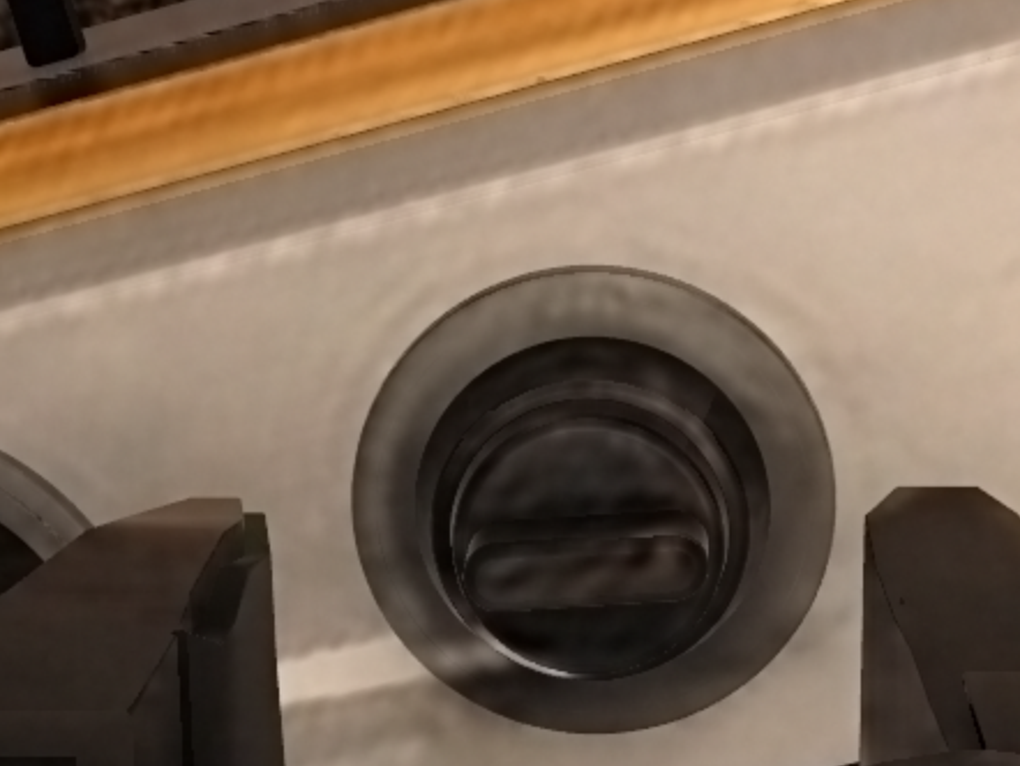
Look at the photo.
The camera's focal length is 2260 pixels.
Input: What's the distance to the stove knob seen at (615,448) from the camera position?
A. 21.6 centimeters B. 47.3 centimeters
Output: A
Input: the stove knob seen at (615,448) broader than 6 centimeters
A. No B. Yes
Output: A
